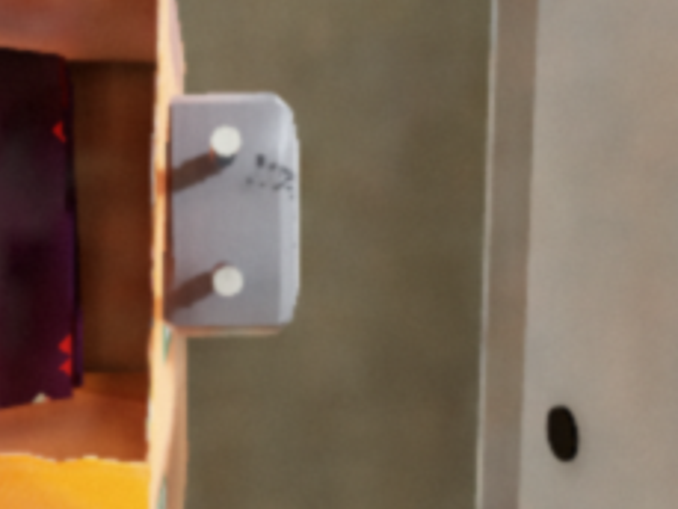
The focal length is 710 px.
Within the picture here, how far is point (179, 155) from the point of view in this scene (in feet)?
0.36

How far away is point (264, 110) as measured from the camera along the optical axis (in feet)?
0.38

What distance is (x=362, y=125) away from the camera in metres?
0.42

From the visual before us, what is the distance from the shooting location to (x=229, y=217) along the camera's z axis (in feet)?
0.37

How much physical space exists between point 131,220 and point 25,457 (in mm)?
99

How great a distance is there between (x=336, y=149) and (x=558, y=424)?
18.7 centimetres

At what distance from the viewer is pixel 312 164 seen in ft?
1.36

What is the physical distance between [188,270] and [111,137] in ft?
0.29

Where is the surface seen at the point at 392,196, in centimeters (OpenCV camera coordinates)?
(2.9, -3.3, 42.4)

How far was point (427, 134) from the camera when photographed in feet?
1.39

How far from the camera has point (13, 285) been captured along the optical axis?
0.469 feet

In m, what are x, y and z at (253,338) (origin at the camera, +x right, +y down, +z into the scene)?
(-0.051, 0.050, 0.418)

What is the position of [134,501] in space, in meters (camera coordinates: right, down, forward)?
(-0.030, 0.037, 0.102)

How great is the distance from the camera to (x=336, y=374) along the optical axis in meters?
0.43

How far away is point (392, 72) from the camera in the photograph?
417 millimetres

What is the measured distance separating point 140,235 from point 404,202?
0.832ft
